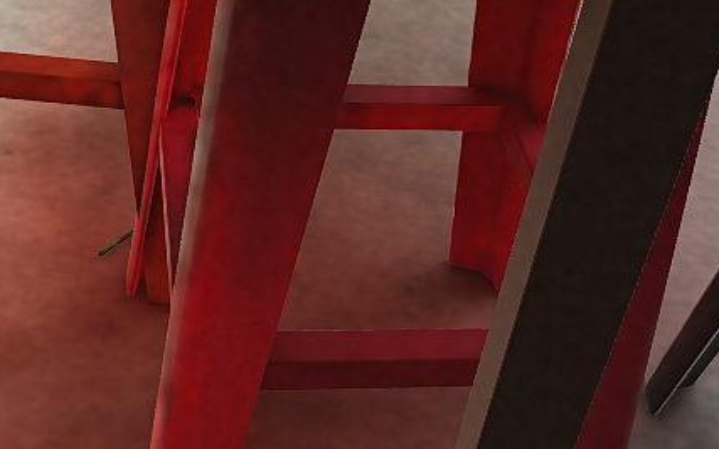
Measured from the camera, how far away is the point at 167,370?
2.308ft

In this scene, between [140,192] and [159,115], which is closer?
[159,115]

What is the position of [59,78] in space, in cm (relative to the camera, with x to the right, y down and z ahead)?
(-20.4, -10.0, 85.2)

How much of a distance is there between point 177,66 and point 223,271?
0.255 m

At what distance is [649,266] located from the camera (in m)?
0.686

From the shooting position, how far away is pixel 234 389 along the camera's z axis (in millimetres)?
687

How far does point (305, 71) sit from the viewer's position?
0.577 meters

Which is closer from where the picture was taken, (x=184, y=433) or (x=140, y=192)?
(x=184, y=433)

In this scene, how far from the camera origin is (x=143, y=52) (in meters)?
0.842

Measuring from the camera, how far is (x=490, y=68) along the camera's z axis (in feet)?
2.966

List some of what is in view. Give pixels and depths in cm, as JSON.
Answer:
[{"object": "red stool", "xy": [243, 29], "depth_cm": 56.3}]

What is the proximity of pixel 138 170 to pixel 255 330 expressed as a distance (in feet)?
0.887

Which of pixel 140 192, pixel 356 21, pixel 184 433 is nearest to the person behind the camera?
pixel 356 21

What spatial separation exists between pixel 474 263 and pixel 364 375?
1.195ft

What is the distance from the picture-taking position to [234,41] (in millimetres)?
569

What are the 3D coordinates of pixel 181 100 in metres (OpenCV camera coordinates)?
(-0.122, -0.085, 0.856)

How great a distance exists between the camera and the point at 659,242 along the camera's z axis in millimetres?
677

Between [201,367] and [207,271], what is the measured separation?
0.208 feet
